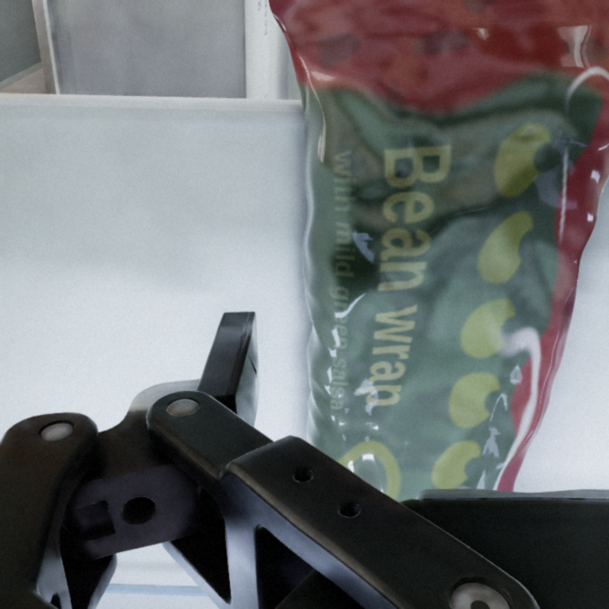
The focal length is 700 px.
Question: how do i move the hand so it points straight at the spot at (200, 37), left/right and up/down
Answer: Shift it 7.6 cm to the left and 5.8 cm up.

Question: Give the end-effector-frame move to the spot at (253, 32), all three parts.
Answer: Shift 5.7 cm to the left, 5.9 cm up and 14.9 cm forward.

Question: Report the horizontal and vertical correction that brings the gripper in line with the spot at (320, 40).
Answer: Jog 3.0 cm to the left and 6.4 cm up.

Question: Along the direction of approach, how far does the spot at (320, 40) lie ahead of the tips?
Answer: Still 1.4 cm.

